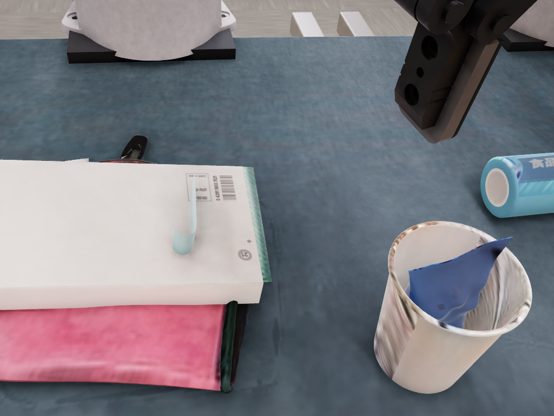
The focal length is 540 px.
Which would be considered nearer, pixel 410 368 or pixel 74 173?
pixel 410 368

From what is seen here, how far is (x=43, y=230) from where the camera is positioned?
0.340 meters

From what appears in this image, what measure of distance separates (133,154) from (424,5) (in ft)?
1.210

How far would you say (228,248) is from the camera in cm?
35.4

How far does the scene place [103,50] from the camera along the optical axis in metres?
0.549

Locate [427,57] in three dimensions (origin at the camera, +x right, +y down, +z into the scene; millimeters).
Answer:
(41, -41, 149)

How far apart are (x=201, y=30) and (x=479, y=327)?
0.406 m

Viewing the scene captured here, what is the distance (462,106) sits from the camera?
0.509ft

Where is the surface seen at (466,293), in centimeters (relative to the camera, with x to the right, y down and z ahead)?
(10.2, 4.6, 29.3)

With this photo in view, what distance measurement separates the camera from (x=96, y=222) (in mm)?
352

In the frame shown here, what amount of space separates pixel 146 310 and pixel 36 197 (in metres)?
0.108

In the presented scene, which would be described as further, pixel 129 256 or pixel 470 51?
pixel 129 256

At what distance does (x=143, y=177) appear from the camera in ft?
1.274

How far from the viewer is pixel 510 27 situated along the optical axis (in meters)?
0.667

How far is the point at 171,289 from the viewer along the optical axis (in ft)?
1.081

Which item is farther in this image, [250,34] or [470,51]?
[250,34]

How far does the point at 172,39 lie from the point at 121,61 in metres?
0.059
